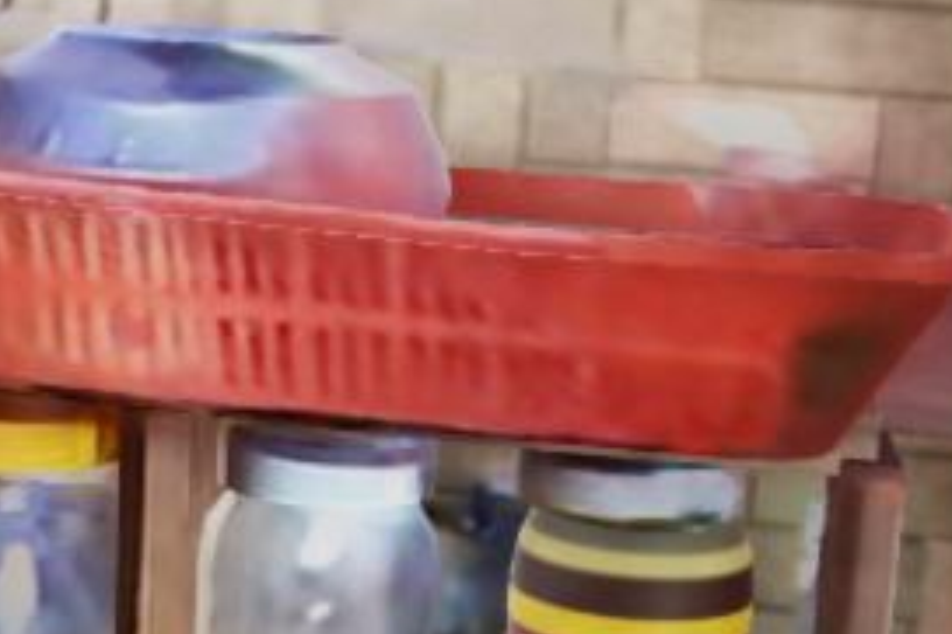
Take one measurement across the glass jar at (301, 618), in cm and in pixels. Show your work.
True size ~ 7.0 cm
Edge pixels: (196, 613), (433, 626)
Size in the image = sqrt((433 - 196)**2 + (626 - 613)**2) = 237 px
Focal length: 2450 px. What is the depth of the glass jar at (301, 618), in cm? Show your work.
Distance from the camera = focal length * true size / size in the image = 2450 * 7.0 / 237 = 72.4 cm
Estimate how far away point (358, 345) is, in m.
0.623
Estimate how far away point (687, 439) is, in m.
0.622
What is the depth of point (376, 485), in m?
0.706
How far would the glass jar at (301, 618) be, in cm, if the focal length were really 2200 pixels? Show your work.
Distance from the camera = focal length * true size / size in the image = 2200 * 7.0 / 237 = 65.0 cm
